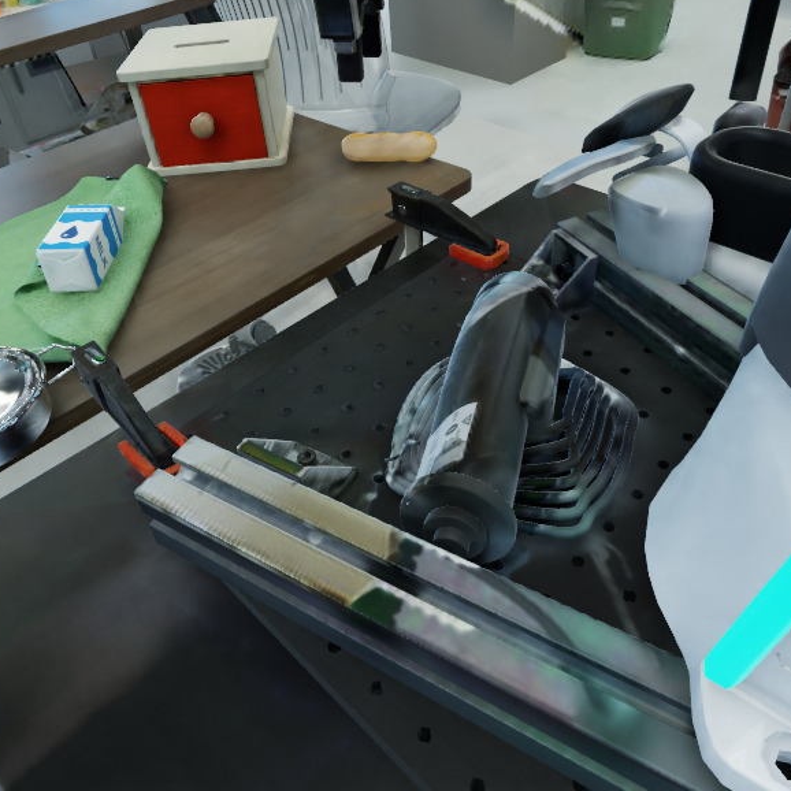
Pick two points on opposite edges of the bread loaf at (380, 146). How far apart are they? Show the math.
Actual size ≈ 9.8 cm
Edge pixels: (342, 146), (437, 146)
Apparent size = 437 − 342 = 95 px
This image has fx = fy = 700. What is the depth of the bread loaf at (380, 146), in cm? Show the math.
Distance = focal length × actual size ÷ apparent size = 700 × 9.8 ÷ 95 = 72.2 cm
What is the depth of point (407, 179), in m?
0.69
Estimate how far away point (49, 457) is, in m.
1.42
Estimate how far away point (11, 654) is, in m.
0.31
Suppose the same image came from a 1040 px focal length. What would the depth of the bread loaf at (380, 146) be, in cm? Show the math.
Distance = focal length × actual size ÷ apparent size = 1040 × 9.8 ÷ 95 = 107.3 cm
